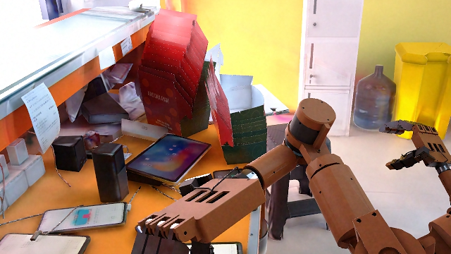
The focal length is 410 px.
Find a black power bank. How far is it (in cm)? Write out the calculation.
Location: (110, 173)
Opposite edges: (106, 142), (114, 202)
Apparent span = sqrt((114 - 106)^2 + (202 - 142)^2) = 61 px
True span ≈ 13.8 cm
Distance = focal length * true span / apparent span = 410 * 13.8 / 61 = 92.8 cm
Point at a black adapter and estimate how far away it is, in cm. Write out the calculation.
Location: (67, 156)
Opposite edges: (66, 136), (73, 171)
Apparent span = sqrt((73 - 66)^2 + (171 - 136)^2) = 36 px
True span ≈ 9.5 cm
Distance = focal length * true span / apparent span = 410 * 9.5 / 36 = 108.2 cm
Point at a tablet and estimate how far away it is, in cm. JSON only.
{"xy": [149, 170], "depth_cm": 97.9}
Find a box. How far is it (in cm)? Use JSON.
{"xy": [252, 109], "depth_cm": 102.8}
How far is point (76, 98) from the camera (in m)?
1.281
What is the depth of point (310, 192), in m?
2.401
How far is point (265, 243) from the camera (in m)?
1.722
